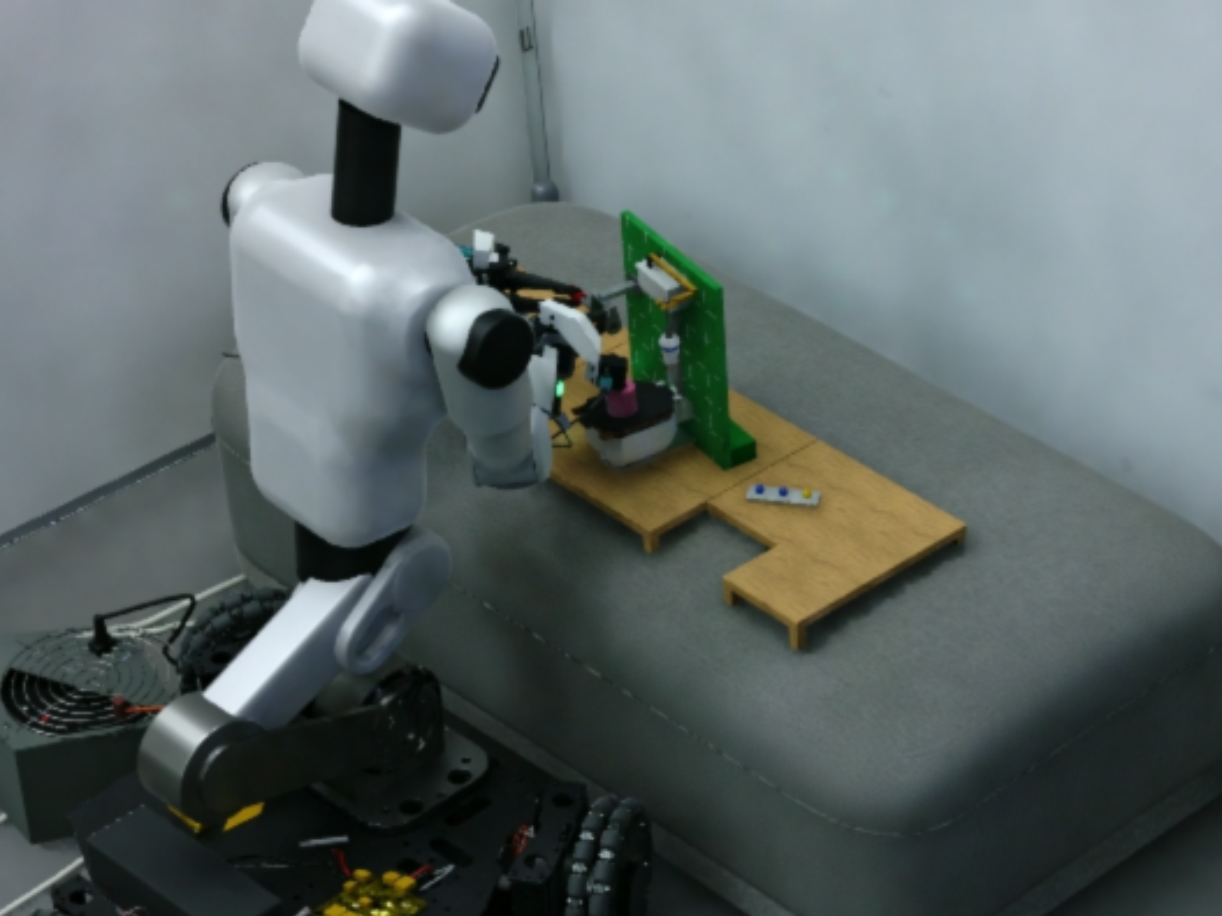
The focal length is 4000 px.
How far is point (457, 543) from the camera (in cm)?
440.4
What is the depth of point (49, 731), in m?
4.435
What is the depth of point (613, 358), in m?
4.255
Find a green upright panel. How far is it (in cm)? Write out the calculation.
Position in the image: (699, 411)
Edges: (662, 236), (667, 456)
Span in pixels = sqrt((667 - 662)**2 + (456 - 236)**2) = 220 px
Actual span ~ 24.6 cm
Depth = focal length * actual span / span in pixels = 4000 * 24.6 / 220 = 447.3 cm
